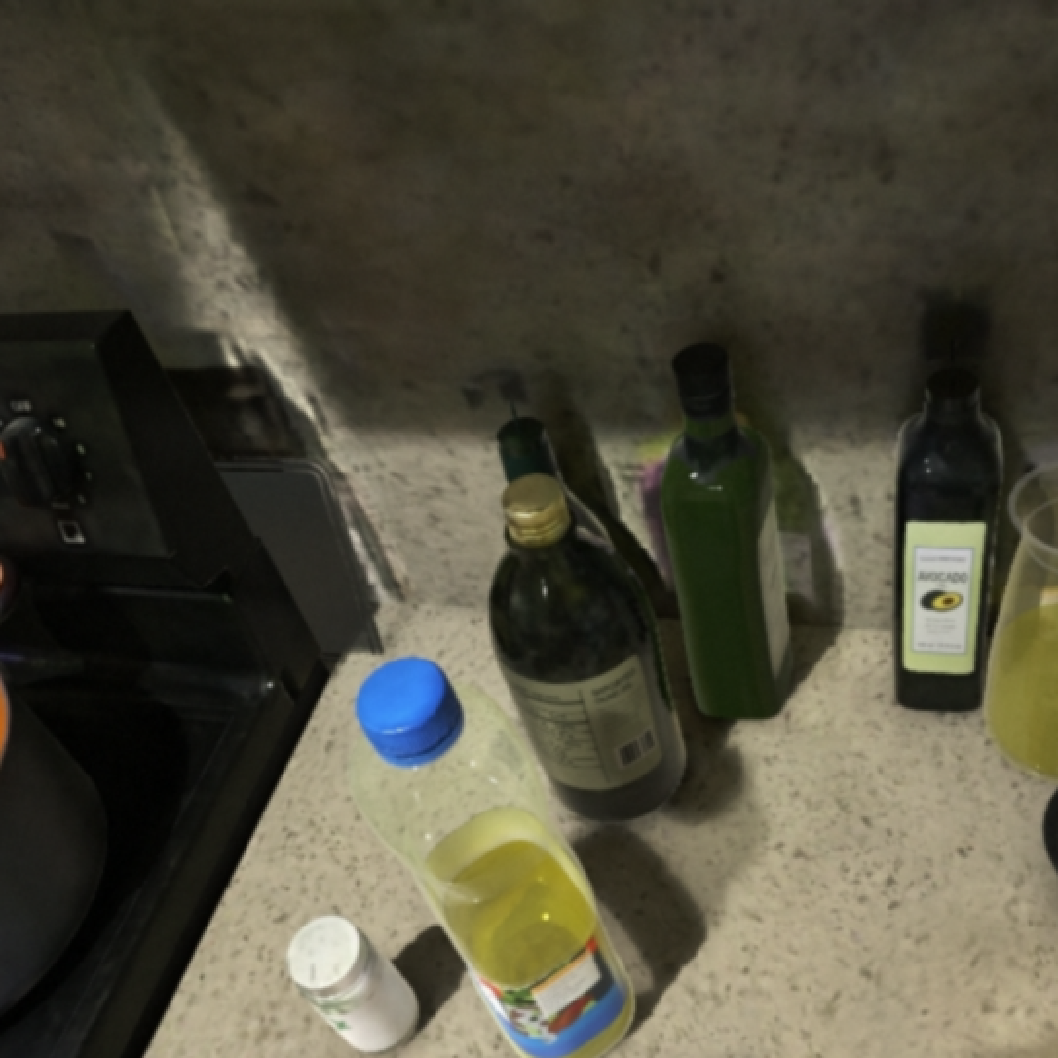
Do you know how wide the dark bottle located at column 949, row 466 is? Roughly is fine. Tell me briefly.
The dark bottle located at column 949, row 466 measures 5 centimeters across.
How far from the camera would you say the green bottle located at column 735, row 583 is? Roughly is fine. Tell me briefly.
The camera is separated from the green bottle located at column 735, row 583 by 67 centimeters.
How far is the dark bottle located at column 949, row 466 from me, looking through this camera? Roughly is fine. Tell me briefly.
From the lens, the dark bottle located at column 949, row 466 is about 60 centimeters away.
